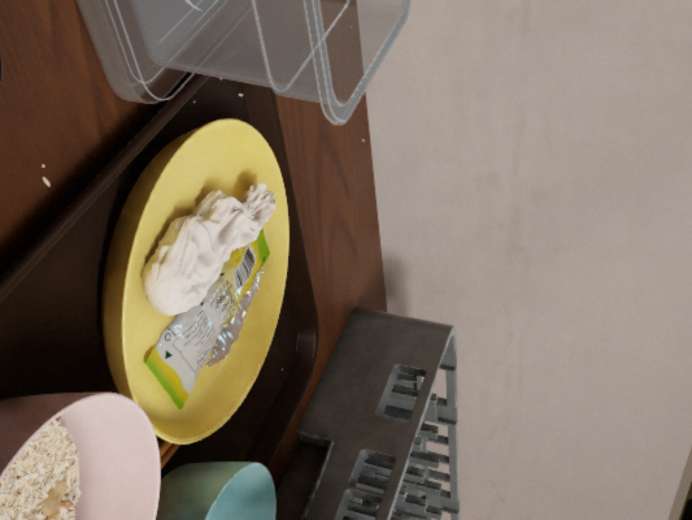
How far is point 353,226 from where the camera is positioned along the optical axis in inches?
28.43

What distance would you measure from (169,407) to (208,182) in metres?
0.131

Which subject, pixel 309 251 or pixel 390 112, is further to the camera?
pixel 390 112

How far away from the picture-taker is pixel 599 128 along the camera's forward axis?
0.643 meters

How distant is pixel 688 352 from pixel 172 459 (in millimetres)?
552

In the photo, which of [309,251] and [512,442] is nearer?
[309,251]

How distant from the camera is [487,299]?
2.679 feet

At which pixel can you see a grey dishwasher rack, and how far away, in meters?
(386,393), 0.679 meters

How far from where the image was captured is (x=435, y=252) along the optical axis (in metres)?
0.798

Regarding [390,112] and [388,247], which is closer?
[390,112]

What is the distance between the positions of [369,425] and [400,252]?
0.744 feet

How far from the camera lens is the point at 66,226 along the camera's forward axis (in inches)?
12.19

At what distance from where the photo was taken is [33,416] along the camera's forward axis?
26.9 centimetres

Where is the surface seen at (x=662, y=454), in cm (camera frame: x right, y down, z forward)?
(36.5, 22.4, 88.3)

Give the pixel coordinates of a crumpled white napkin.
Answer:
(196,269)

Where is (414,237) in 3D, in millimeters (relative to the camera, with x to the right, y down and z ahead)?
(72, -24, 793)

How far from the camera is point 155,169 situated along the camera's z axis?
361 mm

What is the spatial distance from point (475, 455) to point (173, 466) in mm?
637

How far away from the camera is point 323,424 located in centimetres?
65.5
